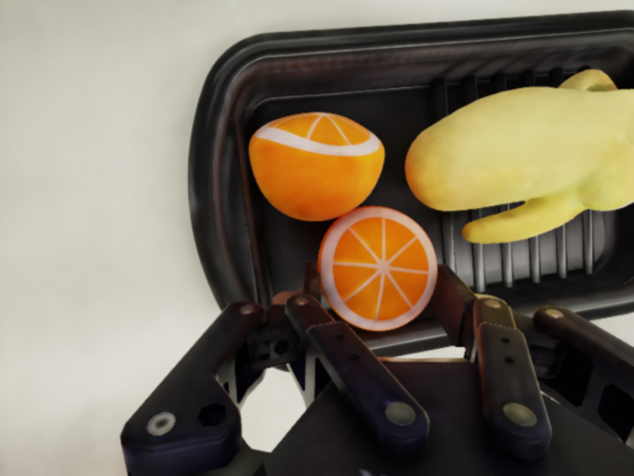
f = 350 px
The point at x=344, y=45 appears at a camera distance of 15 cm.
The point at x=88, y=309 lies at roughly 18 cm from the camera.
Between the halved toy orange located at x=366, y=276 and the point at x=559, y=77, the one that lies farther from the camera is the point at x=559, y=77.
